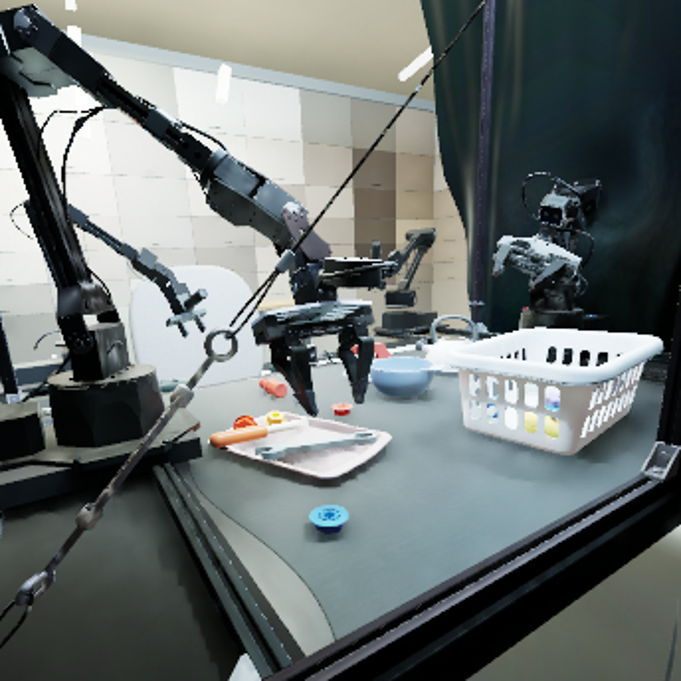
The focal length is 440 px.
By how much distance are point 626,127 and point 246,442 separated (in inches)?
41.98

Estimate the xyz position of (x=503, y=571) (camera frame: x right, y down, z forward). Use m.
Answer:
(0.115, 0.166, 0.301)

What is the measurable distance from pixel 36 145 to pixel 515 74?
3.864 feet

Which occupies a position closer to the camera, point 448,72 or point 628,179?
point 628,179

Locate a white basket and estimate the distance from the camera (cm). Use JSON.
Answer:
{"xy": [583, 402], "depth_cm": 50.4}

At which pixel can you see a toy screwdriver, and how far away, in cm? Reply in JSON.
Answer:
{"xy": [262, 432], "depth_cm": 58.7}

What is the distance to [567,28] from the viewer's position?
3.695 ft

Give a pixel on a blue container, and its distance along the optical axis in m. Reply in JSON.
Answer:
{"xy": [418, 377], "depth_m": 0.765}

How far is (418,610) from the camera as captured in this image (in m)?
0.272

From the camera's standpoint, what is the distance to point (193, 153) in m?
0.497

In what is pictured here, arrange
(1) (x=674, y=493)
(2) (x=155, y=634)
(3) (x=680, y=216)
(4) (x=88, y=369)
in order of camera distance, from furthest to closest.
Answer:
(3) (x=680, y=216) → (4) (x=88, y=369) → (1) (x=674, y=493) → (2) (x=155, y=634)

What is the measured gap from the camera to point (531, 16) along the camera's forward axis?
3.879ft

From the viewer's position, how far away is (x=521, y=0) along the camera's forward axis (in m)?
1.205

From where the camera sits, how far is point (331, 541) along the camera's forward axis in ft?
1.213

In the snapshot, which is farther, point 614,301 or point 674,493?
point 614,301

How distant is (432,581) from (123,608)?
0.231 m

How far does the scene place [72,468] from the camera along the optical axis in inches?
17.38

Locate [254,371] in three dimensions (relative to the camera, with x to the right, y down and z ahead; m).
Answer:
(-0.330, 0.129, 1.633)

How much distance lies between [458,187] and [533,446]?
1.147 meters

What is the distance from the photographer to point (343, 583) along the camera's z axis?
1.040 feet
